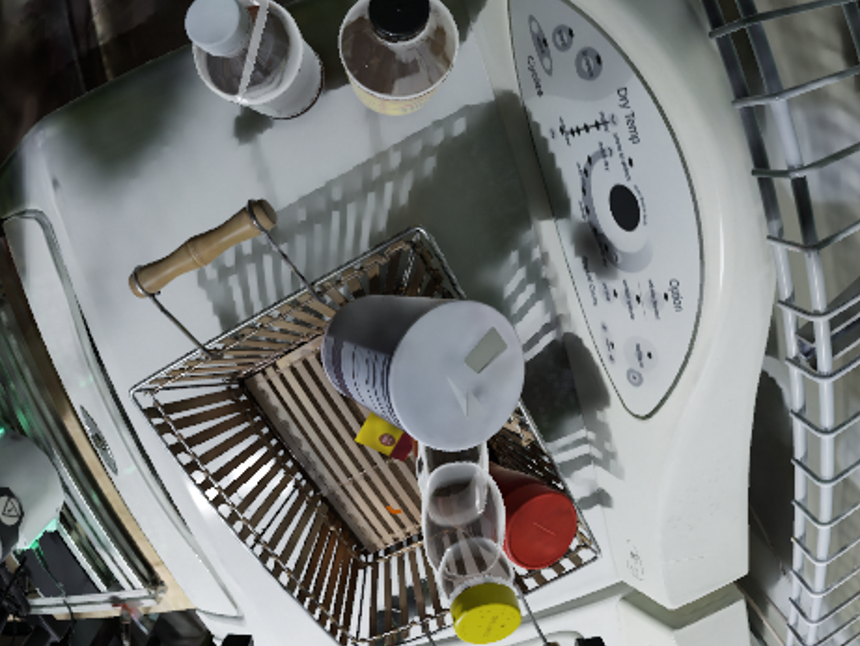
Q: Judging by the image, how wide do you think the canister is?
A: 8.1 cm
Q: Which is at less depth: the slatted basket @ (306, 426) or the bottle @ (403, 88)?
A: the bottle
Q: Estimate the camera's range to the canister.
A: 29.0 cm
